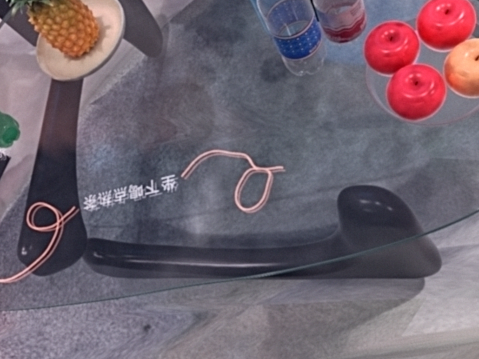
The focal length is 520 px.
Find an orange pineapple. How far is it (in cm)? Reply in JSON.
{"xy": [69, 33], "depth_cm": 91.2}
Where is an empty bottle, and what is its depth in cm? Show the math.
Pixel: (298, 37)
Edges: (265, 22), (310, 3)
Size in pixels = √((310 − 265)² + (22 − 3)²) = 49 px
True size ≈ 6.2 cm
Distance from the camera = focal length × true size ÷ size in pixels = 520 × 6.2 ÷ 49 = 65.8 cm
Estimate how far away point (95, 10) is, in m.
1.01
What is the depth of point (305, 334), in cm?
101.5
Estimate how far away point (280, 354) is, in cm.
101.9
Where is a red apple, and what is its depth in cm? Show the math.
Pixel: (417, 84)
Edges: (386, 92), (445, 92)
Size in pixels = 445 − 386 = 59 px
True size ≈ 7.0 cm
Distance from the camera = focal length × true size ÷ size in pixels = 520 × 7.0 ÷ 59 = 61.7 cm
